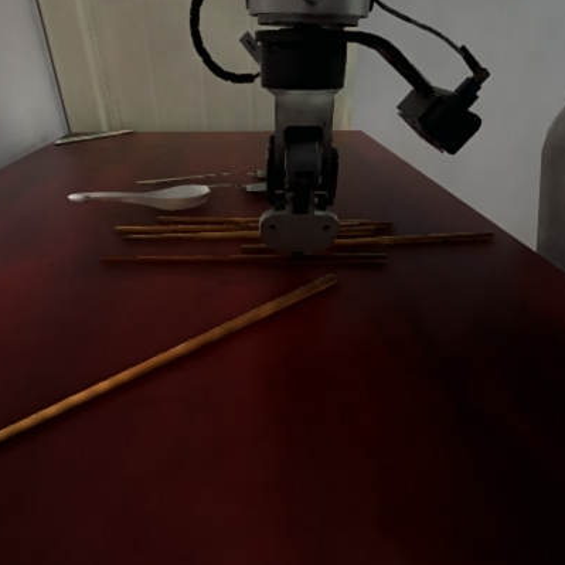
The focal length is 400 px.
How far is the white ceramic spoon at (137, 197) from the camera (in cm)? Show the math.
Actual size ≈ 14.0 cm
Edges: (69, 197), (208, 197)
Size in pixels = 208 - 69 = 139 px
Distance from the camera = focal length · actual size / size in pixels = 400 · 14.0 / 139 = 40.3 cm
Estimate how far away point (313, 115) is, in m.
0.25
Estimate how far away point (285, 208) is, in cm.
28.6
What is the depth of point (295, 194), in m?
0.27
